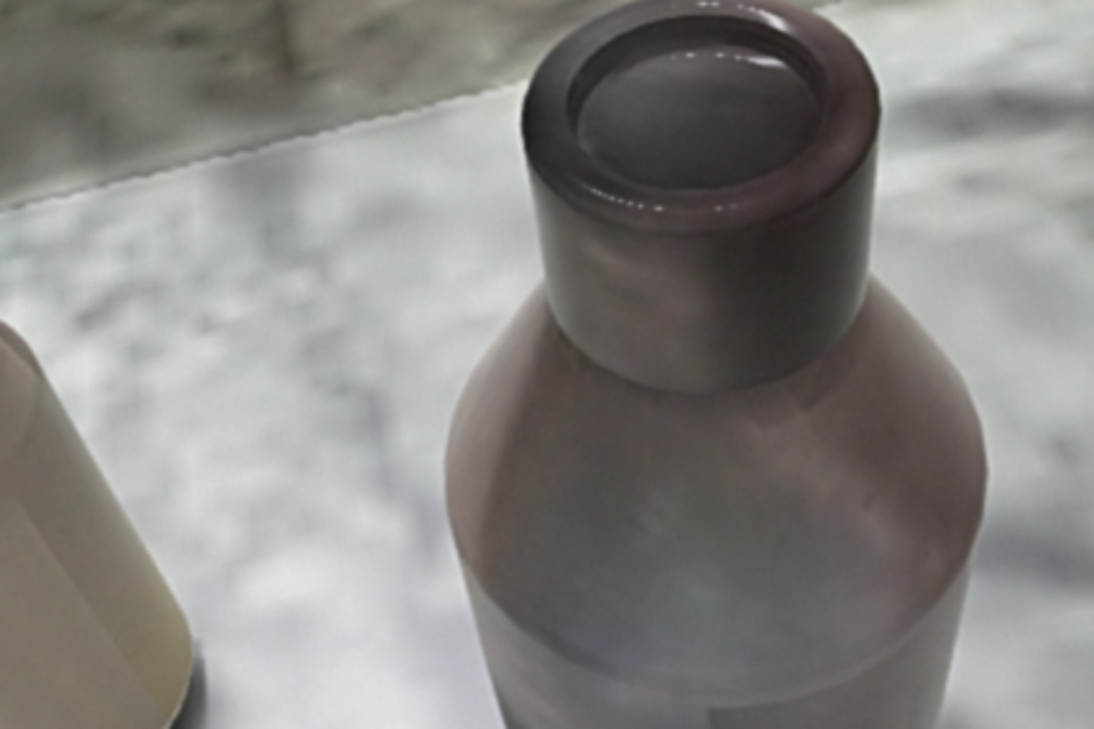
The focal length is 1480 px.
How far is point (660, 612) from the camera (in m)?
0.162
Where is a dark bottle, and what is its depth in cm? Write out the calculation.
Position in the image: (729, 666)
Edges: (470, 607), (965, 596)
Size in the image = sqrt((965 - 470)^2 + (607 - 596)^2) = 495 px
True size ≈ 5.8 cm
Depth = focal length * true size / size in the image = 1480 * 5.8 / 495 = 17.3 cm
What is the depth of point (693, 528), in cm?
15.7
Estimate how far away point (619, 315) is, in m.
0.144
